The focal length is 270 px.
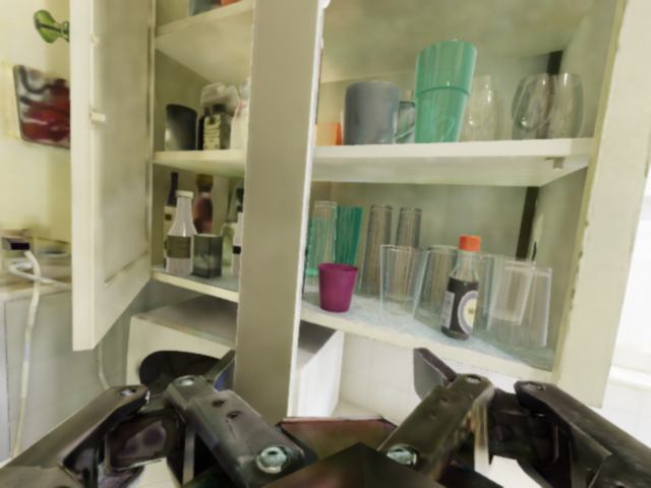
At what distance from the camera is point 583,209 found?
0.331m

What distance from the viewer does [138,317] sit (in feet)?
2.082

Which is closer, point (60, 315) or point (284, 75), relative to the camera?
point (284, 75)

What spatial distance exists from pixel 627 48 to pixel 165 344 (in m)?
0.863

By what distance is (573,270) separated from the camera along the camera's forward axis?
1.104 feet

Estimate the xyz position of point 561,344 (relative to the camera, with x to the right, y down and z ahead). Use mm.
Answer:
(297, 126, 341)

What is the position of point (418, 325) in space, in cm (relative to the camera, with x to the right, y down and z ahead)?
(16.5, 14.5, 48.2)

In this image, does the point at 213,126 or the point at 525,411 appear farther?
the point at 213,126

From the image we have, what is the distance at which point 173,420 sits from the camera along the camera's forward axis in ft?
0.298

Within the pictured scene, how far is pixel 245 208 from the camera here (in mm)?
96

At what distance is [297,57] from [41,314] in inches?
29.87

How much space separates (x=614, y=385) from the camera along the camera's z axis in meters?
0.555

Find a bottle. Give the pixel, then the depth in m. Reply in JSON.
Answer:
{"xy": [175, 255], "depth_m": 0.676}

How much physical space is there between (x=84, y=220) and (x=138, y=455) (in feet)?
1.167

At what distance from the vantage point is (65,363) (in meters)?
0.598

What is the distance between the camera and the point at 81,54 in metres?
0.315

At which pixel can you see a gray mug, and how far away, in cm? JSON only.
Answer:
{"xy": [364, 105], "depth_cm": 44.3}

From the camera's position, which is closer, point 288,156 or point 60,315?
point 288,156

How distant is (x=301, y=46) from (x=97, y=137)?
1.239ft

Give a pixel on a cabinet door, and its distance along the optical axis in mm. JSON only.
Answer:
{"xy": [112, 62], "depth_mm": 400}

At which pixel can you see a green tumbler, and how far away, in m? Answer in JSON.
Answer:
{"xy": [453, 58], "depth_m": 0.384}
